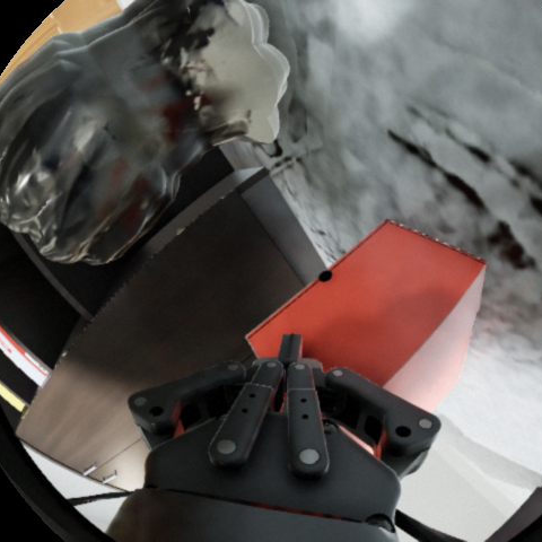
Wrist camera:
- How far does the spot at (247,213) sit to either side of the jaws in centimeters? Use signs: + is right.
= -10.5
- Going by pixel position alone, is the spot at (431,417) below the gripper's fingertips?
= yes
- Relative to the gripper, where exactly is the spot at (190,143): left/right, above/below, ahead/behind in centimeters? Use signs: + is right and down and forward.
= -10.3, -16.1, 6.6
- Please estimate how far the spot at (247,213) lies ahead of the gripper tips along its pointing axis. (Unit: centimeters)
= 29.6
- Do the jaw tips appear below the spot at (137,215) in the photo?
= yes
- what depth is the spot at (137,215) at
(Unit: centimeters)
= 17.6
